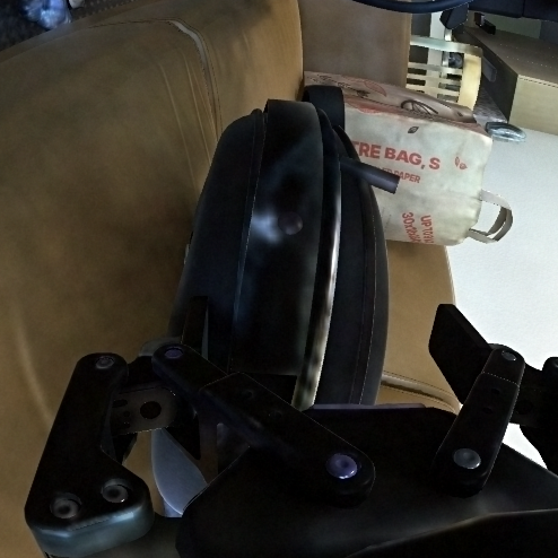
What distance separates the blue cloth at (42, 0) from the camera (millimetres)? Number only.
605
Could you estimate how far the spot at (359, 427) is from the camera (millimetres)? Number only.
90
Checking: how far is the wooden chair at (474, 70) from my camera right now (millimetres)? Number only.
1417
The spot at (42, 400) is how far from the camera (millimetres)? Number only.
175
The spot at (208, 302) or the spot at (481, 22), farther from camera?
spot at (481, 22)
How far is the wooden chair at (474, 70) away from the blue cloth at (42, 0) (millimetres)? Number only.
1466
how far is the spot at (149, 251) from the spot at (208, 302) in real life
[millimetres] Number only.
139
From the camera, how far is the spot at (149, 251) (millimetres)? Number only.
273
